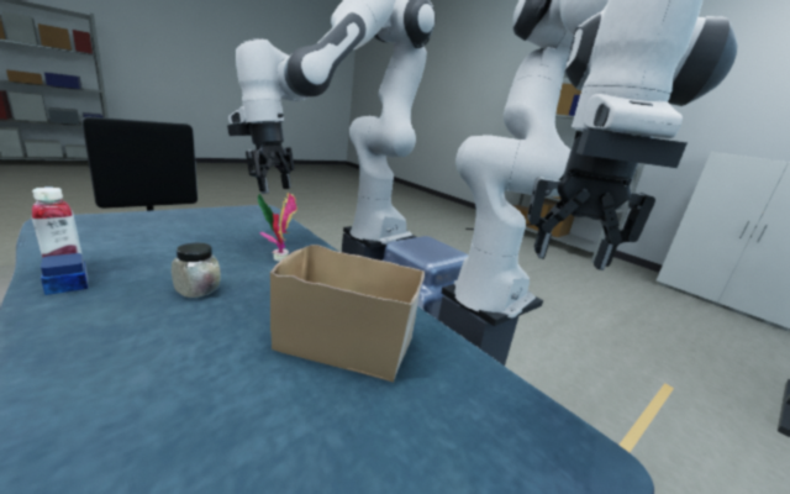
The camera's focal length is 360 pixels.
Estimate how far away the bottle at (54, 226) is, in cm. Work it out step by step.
Real size ≈ 11.1 cm
Endpoints: (49, 200), (61, 254)
Size in pixels = √((61 − 49)² + (254 − 200)²) = 55 px
Distance = focal length × real size ÷ size in pixels = 360 × 11.1 ÷ 55 = 72.7 cm
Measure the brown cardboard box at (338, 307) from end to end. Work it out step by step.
Real size ≈ 24.6 cm
Endpoints: (270, 290), (413, 327)
Size in pixels = √((413 − 270)² + (327 − 290)²) = 148 px
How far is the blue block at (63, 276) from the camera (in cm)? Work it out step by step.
Real size ≈ 8.0 cm
Endpoints: (60, 254), (66, 291)
Size in pixels = √((66 − 60)² + (291 − 254)²) = 37 px
Distance = focal length × real size ÷ size in pixels = 360 × 8.0 ÷ 37 = 77.8 cm
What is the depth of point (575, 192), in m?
0.444
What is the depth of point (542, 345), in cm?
211.7
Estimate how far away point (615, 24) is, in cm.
37.3
